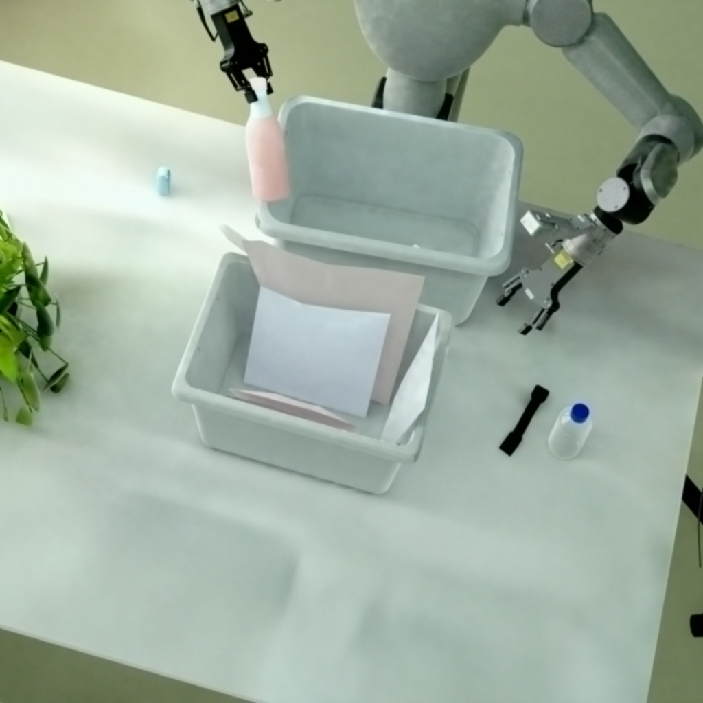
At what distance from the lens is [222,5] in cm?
213.5

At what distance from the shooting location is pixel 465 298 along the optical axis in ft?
8.040

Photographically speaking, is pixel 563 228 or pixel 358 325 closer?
pixel 563 228

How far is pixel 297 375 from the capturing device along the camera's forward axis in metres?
2.389

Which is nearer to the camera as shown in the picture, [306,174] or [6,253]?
[6,253]

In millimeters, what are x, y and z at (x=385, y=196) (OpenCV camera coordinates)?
(66, -299, 2634)

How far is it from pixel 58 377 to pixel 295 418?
46.5cm

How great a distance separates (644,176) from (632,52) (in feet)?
1.142

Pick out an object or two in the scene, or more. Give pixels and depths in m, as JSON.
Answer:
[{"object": "packet", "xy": [399, 411], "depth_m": 2.253}, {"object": "clear bottle", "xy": [570, 432], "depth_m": 2.363}, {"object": "pink drink bottle", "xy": [264, 175], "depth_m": 2.246}, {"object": "green potted plant", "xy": [14, 336], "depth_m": 2.225}]

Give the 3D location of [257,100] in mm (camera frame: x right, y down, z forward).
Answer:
(-150, -402, 2187)

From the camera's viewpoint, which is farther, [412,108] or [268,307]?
[412,108]

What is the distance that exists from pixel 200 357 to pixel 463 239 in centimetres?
64.5

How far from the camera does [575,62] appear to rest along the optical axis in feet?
7.766

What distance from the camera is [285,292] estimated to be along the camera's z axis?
230.3cm

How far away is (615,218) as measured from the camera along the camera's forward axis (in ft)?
7.109

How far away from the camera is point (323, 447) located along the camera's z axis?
2264 millimetres

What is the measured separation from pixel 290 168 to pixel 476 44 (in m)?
0.420

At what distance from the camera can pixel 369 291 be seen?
2.264m
